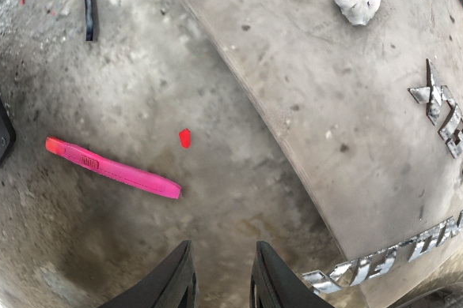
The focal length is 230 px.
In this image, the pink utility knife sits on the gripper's left.
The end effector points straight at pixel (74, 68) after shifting 13.0 centimetres to the left and 7.5 centimetres up.
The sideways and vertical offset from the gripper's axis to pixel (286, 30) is 3.6 centimetres to the right and 8.8 centimetres up.
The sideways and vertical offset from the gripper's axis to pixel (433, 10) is 17.2 centimetres to the right and 13.3 centimetres up.
